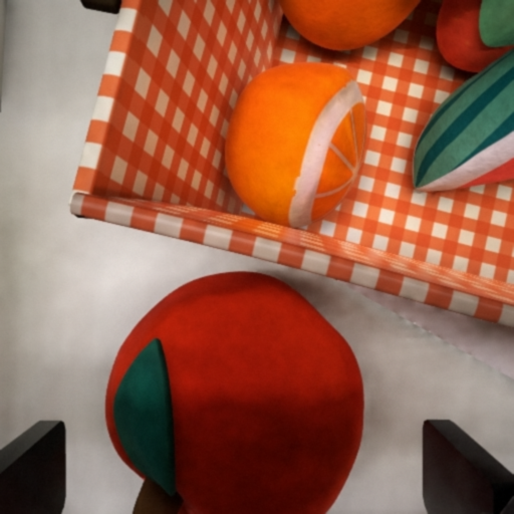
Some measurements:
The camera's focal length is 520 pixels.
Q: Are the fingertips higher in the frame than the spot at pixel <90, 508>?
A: Yes.
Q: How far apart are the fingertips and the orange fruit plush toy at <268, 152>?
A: Close to 8.2 cm.
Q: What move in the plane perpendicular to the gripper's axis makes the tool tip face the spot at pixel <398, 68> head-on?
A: That's 6.0 cm right and 12.6 cm up.
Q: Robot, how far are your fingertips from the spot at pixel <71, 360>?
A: Roughly 9.7 cm.
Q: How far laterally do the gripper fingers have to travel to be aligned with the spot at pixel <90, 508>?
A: 6.0 cm left or so.
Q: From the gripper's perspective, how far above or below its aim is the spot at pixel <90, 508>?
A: Just 4.6 cm down.
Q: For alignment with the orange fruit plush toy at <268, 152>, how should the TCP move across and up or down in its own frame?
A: It's 0.6 cm right and 8.0 cm up.
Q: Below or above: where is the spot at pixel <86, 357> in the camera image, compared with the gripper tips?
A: In the camera image, the spot at pixel <86, 357> is above the gripper tips.
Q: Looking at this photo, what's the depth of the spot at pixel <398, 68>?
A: About 21.3 cm.
